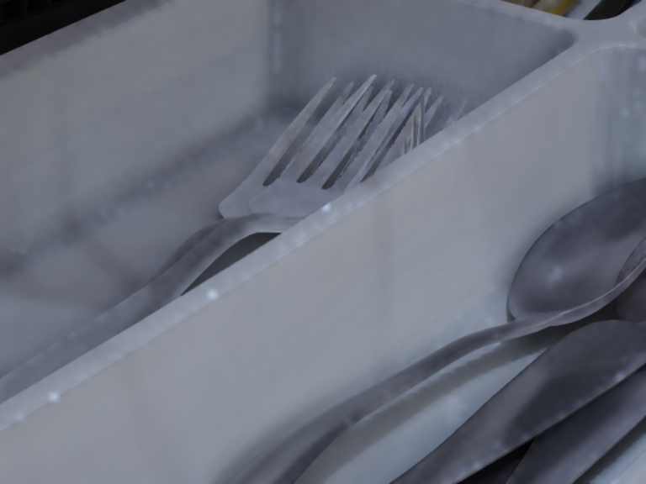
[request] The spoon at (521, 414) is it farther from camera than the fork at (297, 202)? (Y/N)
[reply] N
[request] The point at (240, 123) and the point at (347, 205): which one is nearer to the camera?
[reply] point at (347, 205)
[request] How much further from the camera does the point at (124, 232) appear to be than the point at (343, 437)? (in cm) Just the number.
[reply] 7.6
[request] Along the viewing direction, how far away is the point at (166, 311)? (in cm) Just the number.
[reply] 43.6
